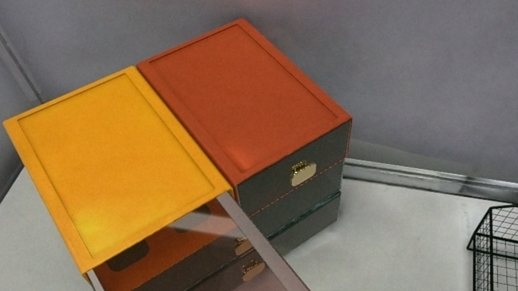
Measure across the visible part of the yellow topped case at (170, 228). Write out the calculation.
Actual size ≈ 16.6 cm
Endpoints: (83, 276), (233, 194)
Apparent size = √((233 - 83)² + (276 - 194)²) = 171 px
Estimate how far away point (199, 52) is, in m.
0.620
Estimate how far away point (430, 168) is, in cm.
87.3
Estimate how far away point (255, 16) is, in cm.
67.1
